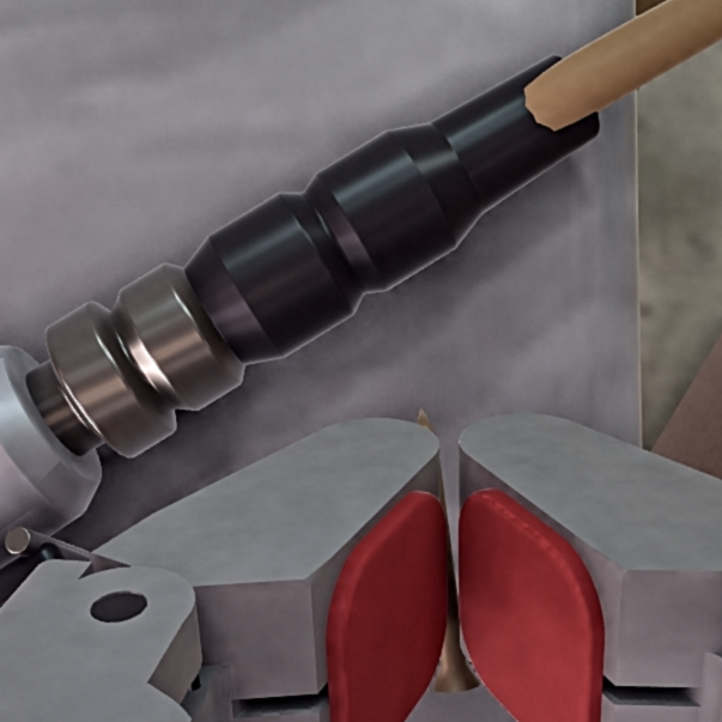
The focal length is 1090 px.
Query: Between the spot at <310, 629> and the spot at <108, 1>, which is nearer the lens?
Result: The spot at <310, 629> is closest.
Query: How far back from the lens is the spot at <405, 709>?
Result: 0.145 metres, roughly.
Query: The spot at <370, 393> is how far from the camera?
Result: Close to 0.193 metres.
Query: Give me the depth of the spot at <674, 701>.
Result: 0.126 metres.
